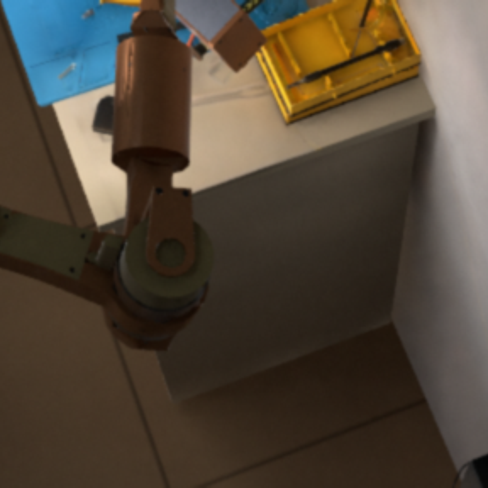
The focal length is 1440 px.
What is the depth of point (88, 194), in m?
1.453
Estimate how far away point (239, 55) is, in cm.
134.3
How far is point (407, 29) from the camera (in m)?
1.497
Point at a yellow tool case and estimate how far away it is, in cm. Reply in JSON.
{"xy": [324, 41], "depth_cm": 150.0}
